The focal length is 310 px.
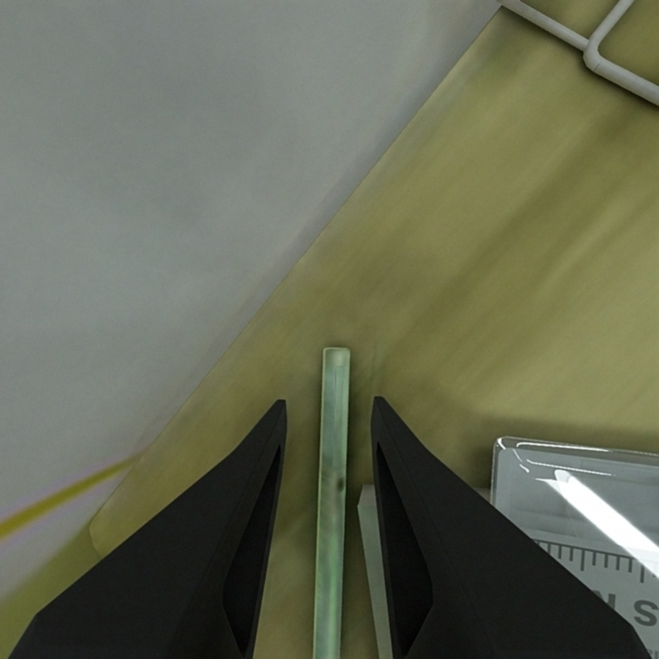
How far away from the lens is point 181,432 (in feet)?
0.532

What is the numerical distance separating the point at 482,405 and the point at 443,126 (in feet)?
0.385

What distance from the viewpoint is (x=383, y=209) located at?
13.8cm

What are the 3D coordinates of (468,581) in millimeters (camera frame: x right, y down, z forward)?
(19, 34, 43)

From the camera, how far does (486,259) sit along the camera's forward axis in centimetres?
12.8

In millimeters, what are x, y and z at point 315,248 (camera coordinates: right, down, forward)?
(-6, -38, 145)

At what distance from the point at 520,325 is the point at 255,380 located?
4.67 inches

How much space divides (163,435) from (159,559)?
0.134 meters

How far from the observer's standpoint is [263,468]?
0.256 feet

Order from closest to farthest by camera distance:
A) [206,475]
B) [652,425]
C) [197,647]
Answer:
[197,647] → [206,475] → [652,425]

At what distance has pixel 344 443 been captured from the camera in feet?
0.439

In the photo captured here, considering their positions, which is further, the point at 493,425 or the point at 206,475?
the point at 493,425

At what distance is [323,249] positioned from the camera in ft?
0.473

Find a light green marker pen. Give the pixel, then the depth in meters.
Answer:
[327, 541], 0.132 meters

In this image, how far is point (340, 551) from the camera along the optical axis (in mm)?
134

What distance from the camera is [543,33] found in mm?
123

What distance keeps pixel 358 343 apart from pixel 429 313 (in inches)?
1.31
